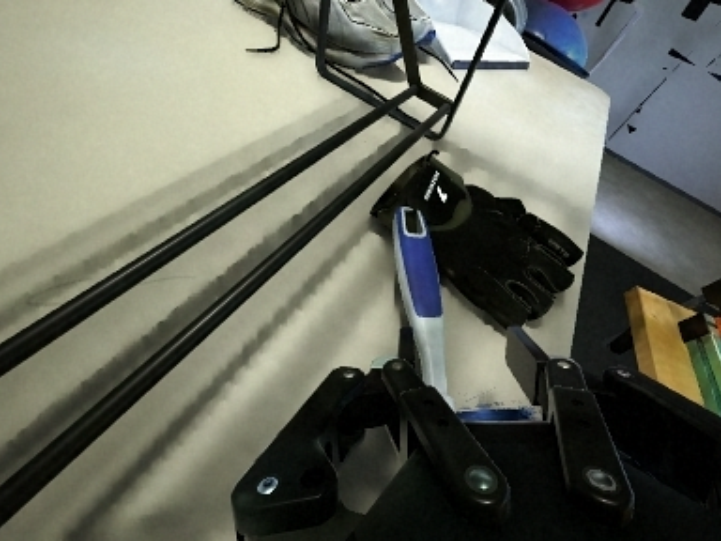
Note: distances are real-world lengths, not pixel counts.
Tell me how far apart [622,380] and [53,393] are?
23.9 cm

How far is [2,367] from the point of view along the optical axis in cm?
12.3

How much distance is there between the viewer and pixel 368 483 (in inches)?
6.11

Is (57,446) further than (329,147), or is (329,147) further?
(329,147)

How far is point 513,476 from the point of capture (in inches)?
2.80

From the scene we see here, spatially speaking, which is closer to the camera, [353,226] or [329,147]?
[329,147]

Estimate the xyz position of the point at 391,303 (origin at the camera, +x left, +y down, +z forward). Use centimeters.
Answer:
(-2.5, 2.3, 21.8)

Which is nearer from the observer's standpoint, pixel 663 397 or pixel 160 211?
pixel 663 397

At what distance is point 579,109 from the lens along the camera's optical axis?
1.741 feet

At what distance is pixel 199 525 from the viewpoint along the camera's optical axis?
5.46 inches

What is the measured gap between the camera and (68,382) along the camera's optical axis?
0.162 m

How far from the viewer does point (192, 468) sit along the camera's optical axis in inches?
5.88

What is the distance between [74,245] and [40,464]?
138 mm

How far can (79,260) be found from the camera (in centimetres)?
19.7

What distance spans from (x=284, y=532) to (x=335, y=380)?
4.8cm

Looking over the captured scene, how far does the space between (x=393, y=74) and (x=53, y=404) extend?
1.566 ft

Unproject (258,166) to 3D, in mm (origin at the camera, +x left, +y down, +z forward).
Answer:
(82, -88, 271)
